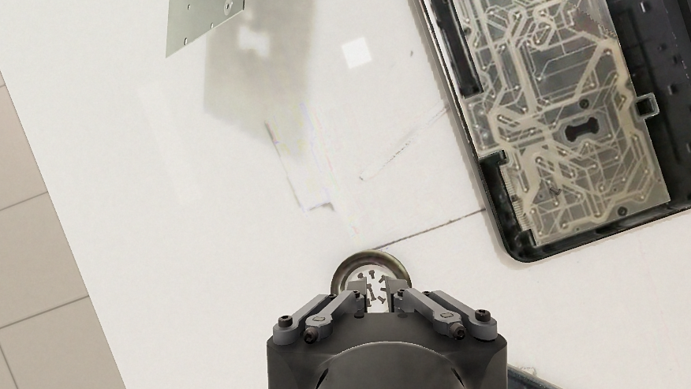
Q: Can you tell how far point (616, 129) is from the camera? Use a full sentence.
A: Seen from the camera, point (616, 129) lies at a depth of 22.6 cm.
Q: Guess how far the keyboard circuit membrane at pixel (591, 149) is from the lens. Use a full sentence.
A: Looking through the camera, the keyboard circuit membrane at pixel (591, 149) is about 22.7 cm away.
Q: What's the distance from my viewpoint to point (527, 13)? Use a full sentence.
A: The camera is separated from point (527, 13) by 23.1 cm.
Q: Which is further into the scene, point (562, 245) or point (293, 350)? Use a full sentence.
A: Of point (562, 245) and point (293, 350), the one farther from the camera is point (562, 245).
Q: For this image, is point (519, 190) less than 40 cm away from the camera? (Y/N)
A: Y
